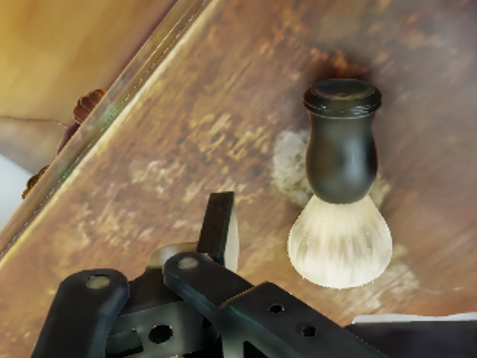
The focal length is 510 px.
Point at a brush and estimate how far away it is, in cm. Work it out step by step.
Location: (345, 209)
Opposite edges: (340, 79), (340, 288)
Apparent size = 288 - 79 = 209 px
True size ≈ 10.3 cm
Distance = focal length · true size / apparent size = 510 · 10.3 / 209 = 25.1 cm
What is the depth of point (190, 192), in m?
0.29
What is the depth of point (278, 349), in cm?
8.7
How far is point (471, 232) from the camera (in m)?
0.32
